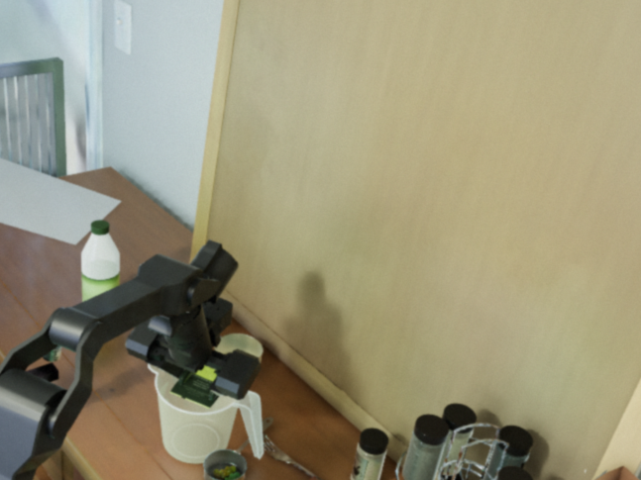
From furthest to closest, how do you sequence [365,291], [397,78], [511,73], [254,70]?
[254,70] → [365,291] → [397,78] → [511,73]

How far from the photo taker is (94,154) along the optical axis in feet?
6.812

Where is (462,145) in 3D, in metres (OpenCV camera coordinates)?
(0.184, -0.122, 1.037)

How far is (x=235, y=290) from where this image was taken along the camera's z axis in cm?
148.8

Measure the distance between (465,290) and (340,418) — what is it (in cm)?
36.5

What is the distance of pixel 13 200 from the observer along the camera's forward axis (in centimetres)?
176.5

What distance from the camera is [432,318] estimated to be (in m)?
1.131

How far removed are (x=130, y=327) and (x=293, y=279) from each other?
1.652 feet

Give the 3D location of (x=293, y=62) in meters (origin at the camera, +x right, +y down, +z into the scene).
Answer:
(-0.042, -0.276, 1.251)

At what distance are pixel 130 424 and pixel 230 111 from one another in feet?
1.805

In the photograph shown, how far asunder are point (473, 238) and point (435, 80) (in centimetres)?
21.2

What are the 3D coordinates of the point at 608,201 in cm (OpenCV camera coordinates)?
(32.5, -4.3, 89.9)

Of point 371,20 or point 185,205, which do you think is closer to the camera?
point 371,20

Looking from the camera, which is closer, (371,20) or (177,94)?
(371,20)

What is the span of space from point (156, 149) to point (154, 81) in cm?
16.1

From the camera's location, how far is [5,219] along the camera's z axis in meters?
1.695

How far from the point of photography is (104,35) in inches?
75.35

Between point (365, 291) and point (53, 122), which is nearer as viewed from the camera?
point (365, 291)

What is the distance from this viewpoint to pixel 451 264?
3.568 ft

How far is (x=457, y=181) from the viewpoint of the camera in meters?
1.054

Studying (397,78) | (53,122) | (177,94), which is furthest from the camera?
(53,122)

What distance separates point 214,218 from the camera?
1495 millimetres
